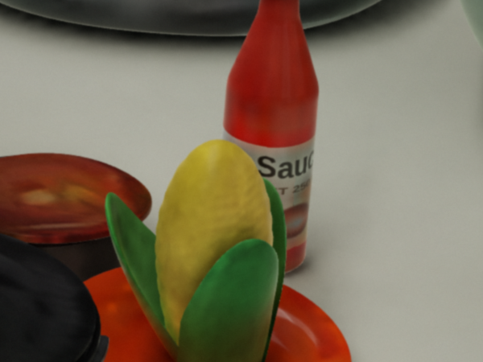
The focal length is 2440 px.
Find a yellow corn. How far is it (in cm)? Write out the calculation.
Location: (179, 278)
Endpoints: (141, 307), (286, 231)
Apparent size = √((286 - 141)² + (307 - 231)²) = 164 px
Actual size ≈ 5.2 cm
Distance = focal length · actual size / apparent size = 2440 · 5.2 / 164 = 77.4 cm
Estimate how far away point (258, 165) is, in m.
0.830
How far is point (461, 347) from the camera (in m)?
0.814
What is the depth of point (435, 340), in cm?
81.7
